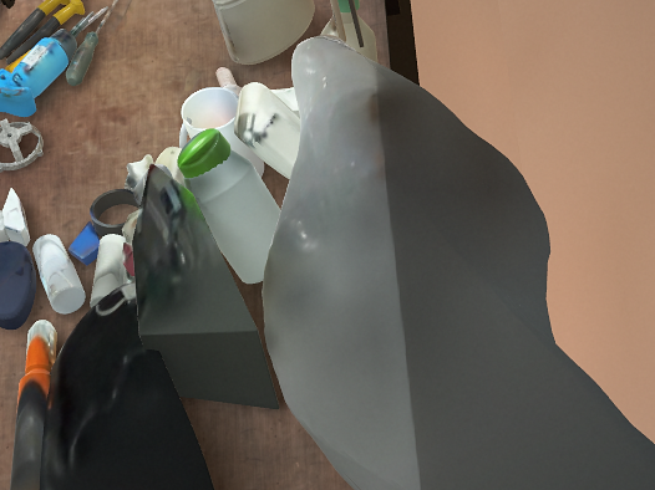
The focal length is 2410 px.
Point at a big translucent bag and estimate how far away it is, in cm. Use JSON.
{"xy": [463, 328], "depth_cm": 289.7}
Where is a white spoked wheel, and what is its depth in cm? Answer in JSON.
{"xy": [10, 132], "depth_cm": 355.9}
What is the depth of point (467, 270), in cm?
291.6
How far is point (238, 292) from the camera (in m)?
3.09
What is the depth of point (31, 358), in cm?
325.8
